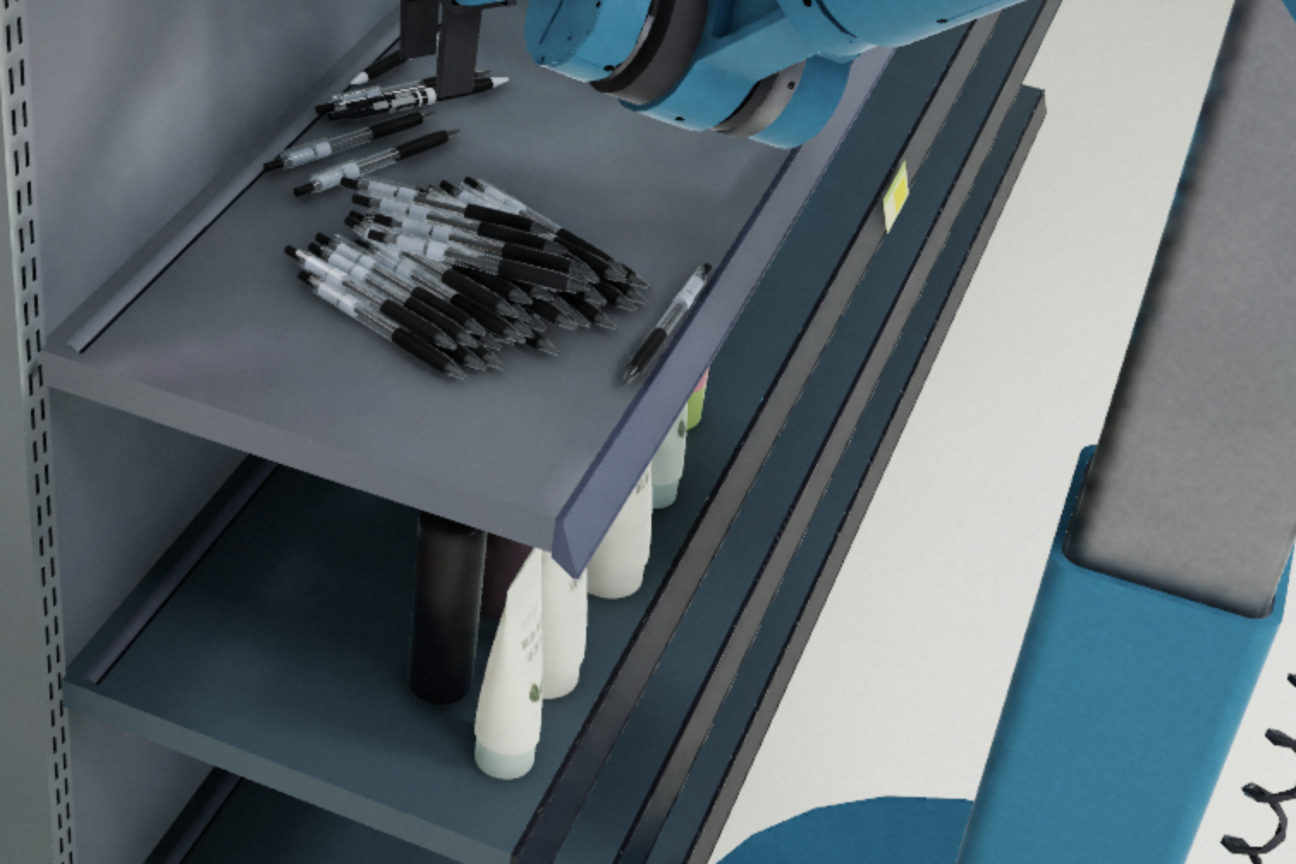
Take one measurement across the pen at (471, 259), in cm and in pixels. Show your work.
Real span ≈ 14.1 cm
Opposite edges: (367, 233), (590, 289)
Span in pixels = √((590 - 367)² + (289 - 233)²) = 230 px
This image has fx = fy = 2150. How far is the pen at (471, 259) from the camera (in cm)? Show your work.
Depth = focal length × real span / span in pixels = 2150 × 14.1 / 230 = 131.8 cm
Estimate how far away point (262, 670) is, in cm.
143.8
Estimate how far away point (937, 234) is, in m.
2.486
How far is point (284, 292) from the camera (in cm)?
131.9
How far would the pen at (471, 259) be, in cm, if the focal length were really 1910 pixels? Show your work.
Depth = focal length × real span / span in pixels = 1910 × 14.1 / 230 = 117.1 cm
